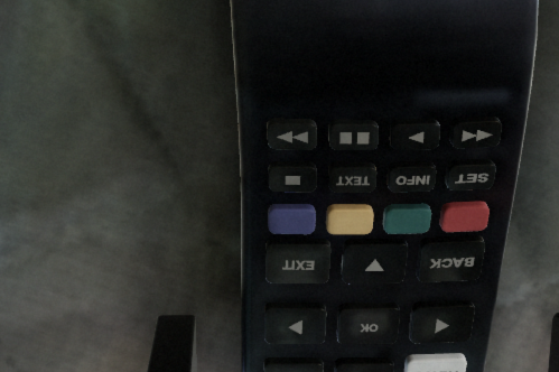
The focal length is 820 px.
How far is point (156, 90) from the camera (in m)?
0.145
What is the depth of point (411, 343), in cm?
14.0
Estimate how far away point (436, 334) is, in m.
0.137
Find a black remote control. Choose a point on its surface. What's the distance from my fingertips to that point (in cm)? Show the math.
Where the fingertips would meet: pixel (367, 343), depth: about 16.6 cm
Black remote control: pixel (306, 195), depth: about 12.6 cm
Ahead = object depth - fingertip depth = 12.6 - 16.6 = -4.0 cm
Right of the fingertips: about -1.6 cm
Down from the fingertips: about -3.2 cm
Total distance = sqrt(ahead^2 + right^2 + down^2) = sqrt((-4.0)^2 + (-1.6)^2 + (-3.2)^2) = 5.4 cm
